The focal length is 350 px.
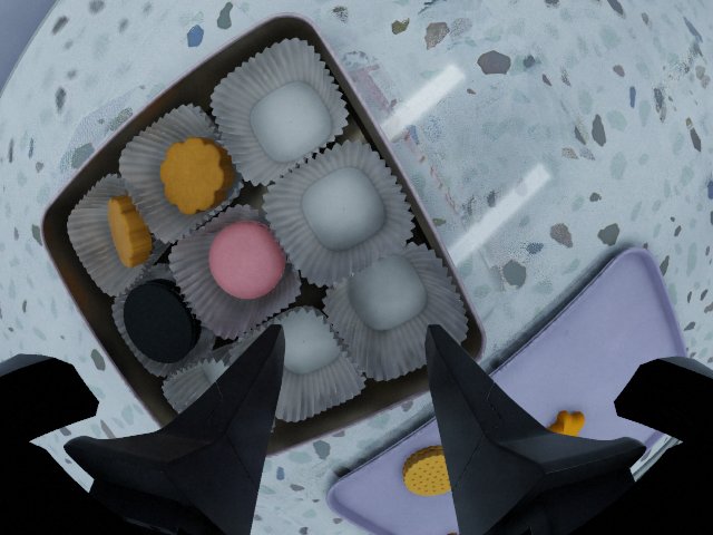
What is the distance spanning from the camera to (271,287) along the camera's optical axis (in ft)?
0.59

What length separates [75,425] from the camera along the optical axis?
0.24 meters

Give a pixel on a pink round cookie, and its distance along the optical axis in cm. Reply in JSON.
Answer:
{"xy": [241, 266], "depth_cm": 17.5}

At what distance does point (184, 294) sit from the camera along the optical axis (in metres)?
0.17

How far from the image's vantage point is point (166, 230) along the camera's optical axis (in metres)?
0.17

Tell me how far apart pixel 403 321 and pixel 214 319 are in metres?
0.11

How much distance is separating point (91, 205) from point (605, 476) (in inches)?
9.66

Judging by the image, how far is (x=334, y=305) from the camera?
6.97 inches

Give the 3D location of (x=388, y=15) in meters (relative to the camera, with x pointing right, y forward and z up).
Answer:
(0.018, 0.163, 0.142)

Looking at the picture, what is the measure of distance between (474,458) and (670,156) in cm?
25.7

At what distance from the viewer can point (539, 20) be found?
0.526 ft

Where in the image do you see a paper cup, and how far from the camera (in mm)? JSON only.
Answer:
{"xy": [306, 220], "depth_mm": 189}

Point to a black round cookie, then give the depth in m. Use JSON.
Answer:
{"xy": [148, 303], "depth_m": 0.163}

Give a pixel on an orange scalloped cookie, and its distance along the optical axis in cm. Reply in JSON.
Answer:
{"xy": [196, 164], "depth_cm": 16.4}

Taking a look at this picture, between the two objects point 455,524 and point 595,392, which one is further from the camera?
point 455,524

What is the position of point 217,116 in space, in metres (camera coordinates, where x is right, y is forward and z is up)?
(-0.064, 0.146, 0.070)

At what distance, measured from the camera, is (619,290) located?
19.8 cm

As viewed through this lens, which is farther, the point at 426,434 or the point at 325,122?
the point at 426,434

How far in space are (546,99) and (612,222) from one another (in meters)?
0.09

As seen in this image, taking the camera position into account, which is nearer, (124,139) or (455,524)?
(124,139)

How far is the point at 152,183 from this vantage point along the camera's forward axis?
168 mm
